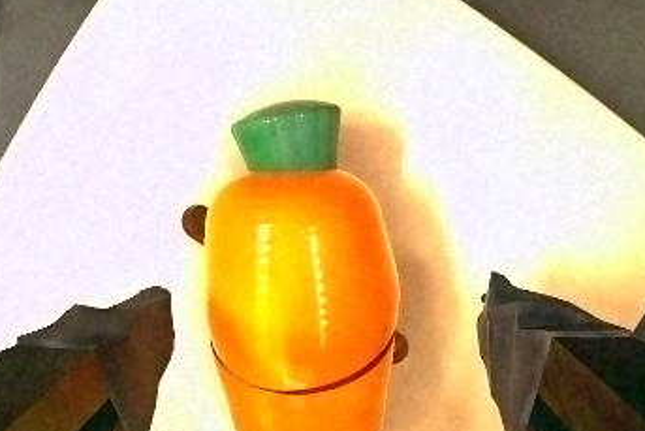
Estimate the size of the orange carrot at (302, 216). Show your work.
True span ≈ 5.0 cm
Endpoints: (302, 100), (302, 391)
Span in pixels = 391 - 100 = 291 px
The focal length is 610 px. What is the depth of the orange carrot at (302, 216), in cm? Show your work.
Distance from the camera = focal length × true span / span in pixels = 610 × 5.0 / 291 = 10.5 cm
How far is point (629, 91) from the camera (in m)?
0.244
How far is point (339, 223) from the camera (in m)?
0.101
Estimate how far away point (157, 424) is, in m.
0.135
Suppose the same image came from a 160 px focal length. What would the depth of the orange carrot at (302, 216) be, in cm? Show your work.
Distance from the camera = focal length × true span / span in pixels = 160 × 5.0 / 291 = 2.7 cm
